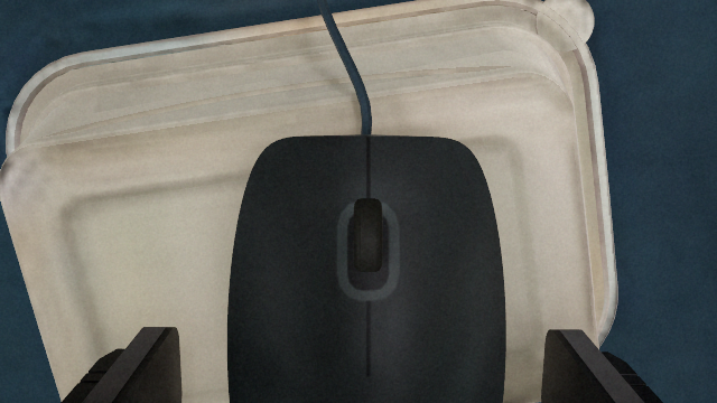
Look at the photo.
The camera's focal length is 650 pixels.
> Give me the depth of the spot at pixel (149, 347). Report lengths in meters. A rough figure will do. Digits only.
0.13
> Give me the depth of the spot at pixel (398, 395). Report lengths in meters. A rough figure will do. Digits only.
0.13
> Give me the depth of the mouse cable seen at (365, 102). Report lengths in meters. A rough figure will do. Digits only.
0.15
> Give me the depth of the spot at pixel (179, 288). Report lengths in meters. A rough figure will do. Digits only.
0.17
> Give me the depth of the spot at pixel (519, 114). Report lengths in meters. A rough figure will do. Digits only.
0.15
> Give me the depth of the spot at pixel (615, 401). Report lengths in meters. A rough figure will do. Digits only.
0.11
